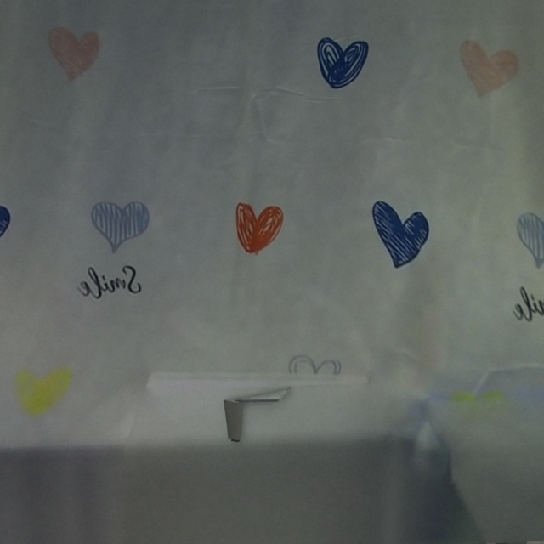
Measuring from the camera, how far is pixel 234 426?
1.584m

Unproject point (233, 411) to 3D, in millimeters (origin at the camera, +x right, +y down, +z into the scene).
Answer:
(-58, 210, 1576)

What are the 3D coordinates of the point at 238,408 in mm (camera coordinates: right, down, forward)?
(-50, 204, 1573)

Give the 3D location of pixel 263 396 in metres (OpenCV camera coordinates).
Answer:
(-0.012, 0.187, 1.574)

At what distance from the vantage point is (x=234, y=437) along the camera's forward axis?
62.60 inches

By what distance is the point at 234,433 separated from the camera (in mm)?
1588

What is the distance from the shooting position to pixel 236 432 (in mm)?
1586

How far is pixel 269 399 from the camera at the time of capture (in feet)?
5.082

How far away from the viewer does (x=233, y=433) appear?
1.589m

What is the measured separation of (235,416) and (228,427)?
0.024 m

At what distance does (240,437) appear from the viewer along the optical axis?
1591 mm

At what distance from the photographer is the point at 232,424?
5.197 feet

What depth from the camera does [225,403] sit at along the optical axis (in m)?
1.577
